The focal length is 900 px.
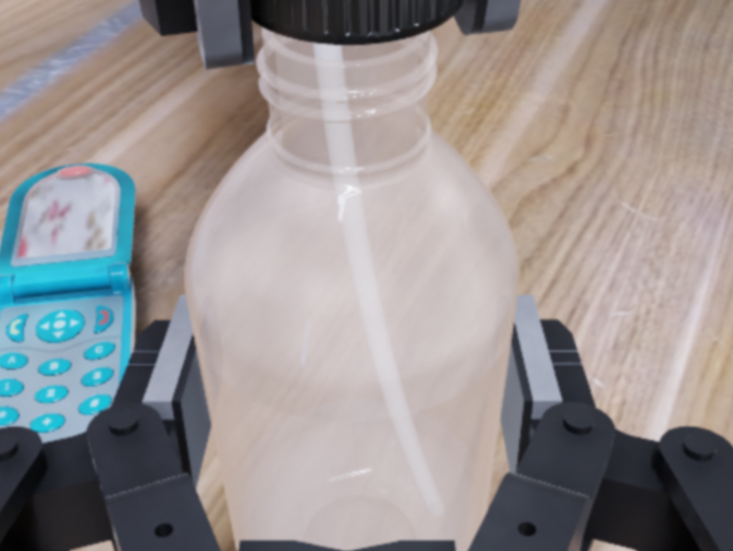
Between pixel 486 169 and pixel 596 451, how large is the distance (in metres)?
0.305

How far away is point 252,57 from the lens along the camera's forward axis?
122 millimetres

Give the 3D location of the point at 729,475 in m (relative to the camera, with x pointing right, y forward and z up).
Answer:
(0.056, 0.136, -0.031)

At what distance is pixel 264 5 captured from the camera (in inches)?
4.64

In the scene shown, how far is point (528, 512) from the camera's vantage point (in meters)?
0.123

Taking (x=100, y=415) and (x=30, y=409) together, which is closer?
(x=100, y=415)

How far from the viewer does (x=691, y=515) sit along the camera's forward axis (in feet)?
0.431

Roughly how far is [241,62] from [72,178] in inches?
11.19

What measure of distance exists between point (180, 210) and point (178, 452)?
26.5 centimetres

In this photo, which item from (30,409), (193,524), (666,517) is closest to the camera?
(193,524)

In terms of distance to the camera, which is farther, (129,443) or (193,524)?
(129,443)

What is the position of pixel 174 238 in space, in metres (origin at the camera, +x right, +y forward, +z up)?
(-0.085, 0.396, 0.016)

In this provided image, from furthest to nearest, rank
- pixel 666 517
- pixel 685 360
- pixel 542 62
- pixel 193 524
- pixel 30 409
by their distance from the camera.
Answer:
1. pixel 542 62
2. pixel 685 360
3. pixel 30 409
4. pixel 666 517
5. pixel 193 524

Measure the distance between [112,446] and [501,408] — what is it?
0.078 meters

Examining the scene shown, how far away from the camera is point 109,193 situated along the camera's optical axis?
37.8 cm

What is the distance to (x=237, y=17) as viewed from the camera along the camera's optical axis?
0.382 feet

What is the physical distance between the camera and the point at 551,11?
56.4 cm

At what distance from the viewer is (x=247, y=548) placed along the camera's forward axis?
5.01 inches

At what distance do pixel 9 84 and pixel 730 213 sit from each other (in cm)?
38.1

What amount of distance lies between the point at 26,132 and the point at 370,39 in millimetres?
389

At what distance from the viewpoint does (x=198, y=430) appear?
0.553 feet

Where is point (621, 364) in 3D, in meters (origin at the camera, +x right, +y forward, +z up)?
(0.097, 0.337, -0.034)
